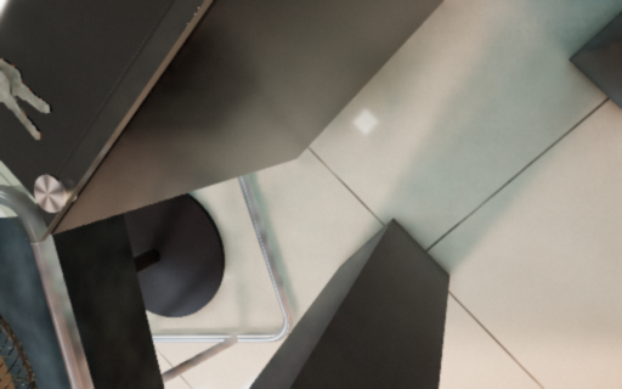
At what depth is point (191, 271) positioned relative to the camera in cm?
94.0

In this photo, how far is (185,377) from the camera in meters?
1.037

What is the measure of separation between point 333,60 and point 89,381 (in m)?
0.445

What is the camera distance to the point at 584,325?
0.738 meters

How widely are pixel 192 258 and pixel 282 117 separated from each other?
502 millimetres

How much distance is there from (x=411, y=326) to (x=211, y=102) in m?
0.361

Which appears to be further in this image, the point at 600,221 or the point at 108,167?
the point at 600,221

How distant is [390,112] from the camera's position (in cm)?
76.8

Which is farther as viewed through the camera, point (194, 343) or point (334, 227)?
point (194, 343)

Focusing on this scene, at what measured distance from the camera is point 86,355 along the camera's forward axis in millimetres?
520

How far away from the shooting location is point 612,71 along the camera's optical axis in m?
0.538

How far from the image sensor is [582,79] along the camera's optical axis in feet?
2.197

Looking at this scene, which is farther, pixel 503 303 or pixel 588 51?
pixel 503 303

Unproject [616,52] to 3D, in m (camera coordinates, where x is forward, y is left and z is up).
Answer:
(0.475, -0.320, 0.148)

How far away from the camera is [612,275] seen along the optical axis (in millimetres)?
710

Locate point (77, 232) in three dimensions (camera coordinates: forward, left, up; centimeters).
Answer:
(51.9, 26.8, -4.4)

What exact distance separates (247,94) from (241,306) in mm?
650
